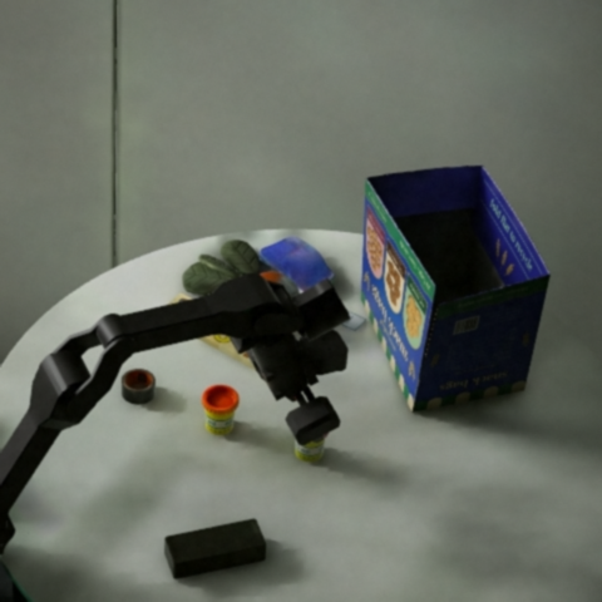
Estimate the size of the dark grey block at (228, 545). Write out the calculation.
True size ≈ 12.8 cm
Edges: (166, 558), (264, 538)
Size in the image = √((264 - 166)² + (558 - 538)²) = 100 px
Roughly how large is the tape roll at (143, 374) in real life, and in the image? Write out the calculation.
True size ≈ 5.3 cm
Edges: (138, 368), (138, 405)
Size in the image = 405 - 368 = 37 px
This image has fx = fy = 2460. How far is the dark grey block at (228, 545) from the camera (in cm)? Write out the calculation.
Distance = focal length × true size / size in the image = 2460 × 12.8 / 100 = 314.9 cm
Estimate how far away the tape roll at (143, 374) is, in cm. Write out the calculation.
Distance = focal length × true size / size in the image = 2460 × 5.3 / 37 = 352.4 cm
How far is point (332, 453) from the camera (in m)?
3.357
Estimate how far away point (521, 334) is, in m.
3.386
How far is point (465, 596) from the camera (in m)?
3.188
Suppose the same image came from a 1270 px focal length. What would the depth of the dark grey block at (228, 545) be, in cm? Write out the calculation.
Distance = focal length × true size / size in the image = 1270 × 12.8 / 100 = 162.6 cm
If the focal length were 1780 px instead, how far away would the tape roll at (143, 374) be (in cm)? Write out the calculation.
Distance = focal length × true size / size in the image = 1780 × 5.3 / 37 = 255.0 cm
